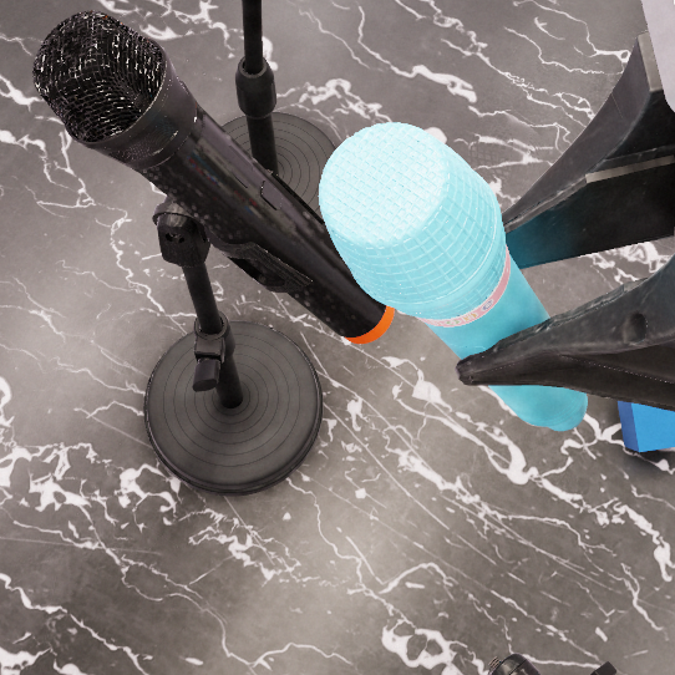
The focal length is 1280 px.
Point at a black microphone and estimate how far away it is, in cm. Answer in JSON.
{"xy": [142, 96], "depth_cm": 48.3}
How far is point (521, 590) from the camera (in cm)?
78.5
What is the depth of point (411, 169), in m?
0.331
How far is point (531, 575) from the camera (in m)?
0.789
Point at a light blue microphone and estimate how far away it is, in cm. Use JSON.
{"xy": [432, 260], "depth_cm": 33.5}
